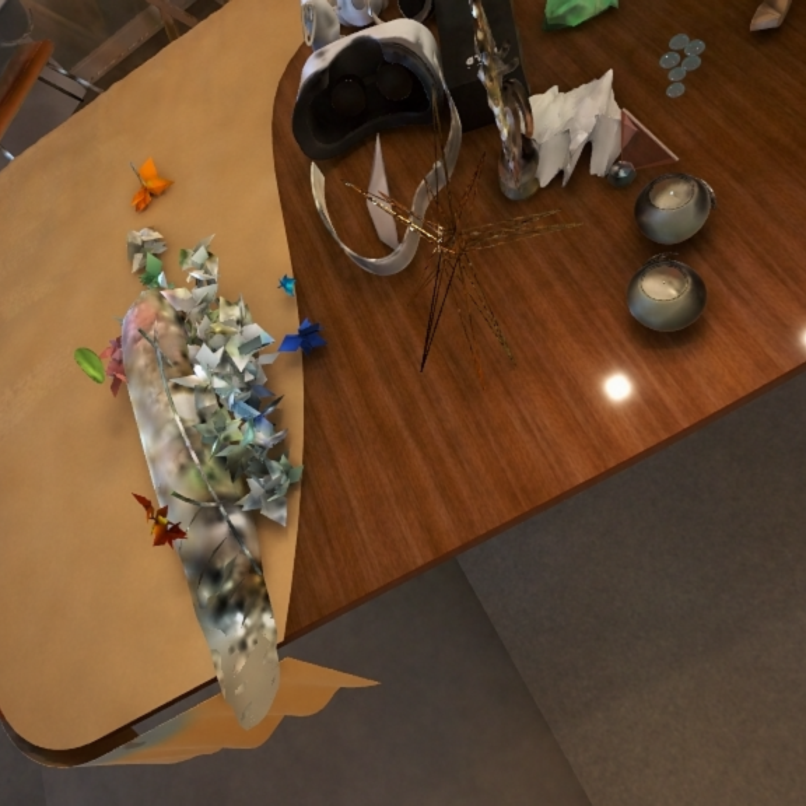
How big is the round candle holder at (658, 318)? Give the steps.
Actual size ≈ 6.1 cm
Edges: (640, 321), (693, 268)
Apparent size = sqrt((693 - 640)^2 + (321 - 268)^2) = 75 px
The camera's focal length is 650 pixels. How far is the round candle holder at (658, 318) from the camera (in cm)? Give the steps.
Depth = focal length * actual size / apparent size = 650 * 6.1 / 75 = 52.9 cm
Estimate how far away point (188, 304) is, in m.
0.74
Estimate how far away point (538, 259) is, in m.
0.67
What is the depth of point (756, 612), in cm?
117.3
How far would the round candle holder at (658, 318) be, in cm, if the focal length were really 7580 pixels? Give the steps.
Depth = focal length * actual size / apparent size = 7580 * 6.1 / 75 = 616.5 cm
